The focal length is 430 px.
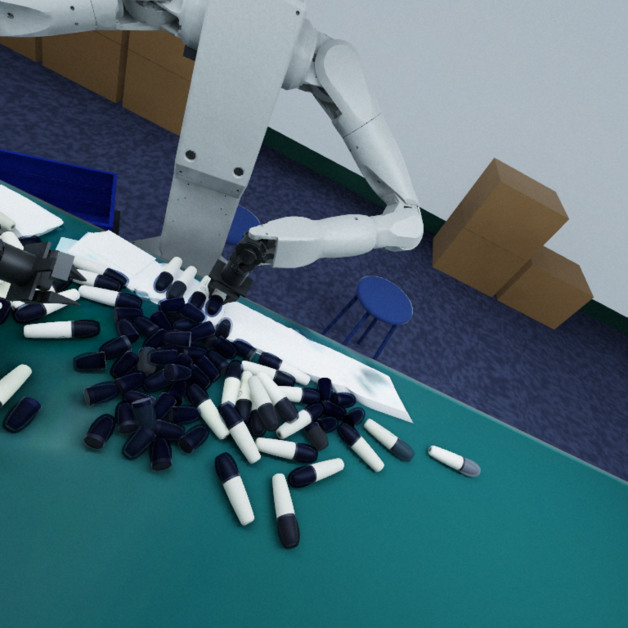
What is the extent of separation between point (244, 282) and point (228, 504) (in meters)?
0.512

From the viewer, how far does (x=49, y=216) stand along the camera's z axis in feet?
3.644

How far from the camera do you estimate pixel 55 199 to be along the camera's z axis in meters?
1.580

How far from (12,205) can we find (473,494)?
138.1 centimetres

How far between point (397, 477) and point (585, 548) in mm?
564

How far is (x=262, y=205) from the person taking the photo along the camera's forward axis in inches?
117.32

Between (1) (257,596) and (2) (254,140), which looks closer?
(1) (257,596)

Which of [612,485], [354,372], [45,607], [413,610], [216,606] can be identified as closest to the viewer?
[45,607]

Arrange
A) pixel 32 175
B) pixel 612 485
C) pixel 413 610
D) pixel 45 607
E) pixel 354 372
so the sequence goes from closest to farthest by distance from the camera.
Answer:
pixel 45 607
pixel 413 610
pixel 354 372
pixel 612 485
pixel 32 175

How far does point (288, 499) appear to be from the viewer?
862 millimetres

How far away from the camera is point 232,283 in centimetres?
103.8

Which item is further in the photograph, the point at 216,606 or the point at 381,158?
the point at 381,158

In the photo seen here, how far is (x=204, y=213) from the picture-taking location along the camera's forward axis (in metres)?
1.232

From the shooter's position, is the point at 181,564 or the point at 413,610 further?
the point at 413,610

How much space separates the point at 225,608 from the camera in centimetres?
72.8

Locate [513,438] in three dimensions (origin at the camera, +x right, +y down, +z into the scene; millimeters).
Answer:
(607, 379, 1301)

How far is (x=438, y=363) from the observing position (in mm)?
2612

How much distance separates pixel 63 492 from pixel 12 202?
759 millimetres

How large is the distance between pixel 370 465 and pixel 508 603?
16.09 inches

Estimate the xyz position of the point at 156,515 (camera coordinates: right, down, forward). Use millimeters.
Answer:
(-286, 366, 779)

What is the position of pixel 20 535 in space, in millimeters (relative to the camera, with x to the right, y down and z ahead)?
(-469, 353, 683)

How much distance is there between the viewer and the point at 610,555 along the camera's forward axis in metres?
1.148

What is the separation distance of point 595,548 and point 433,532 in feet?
1.707
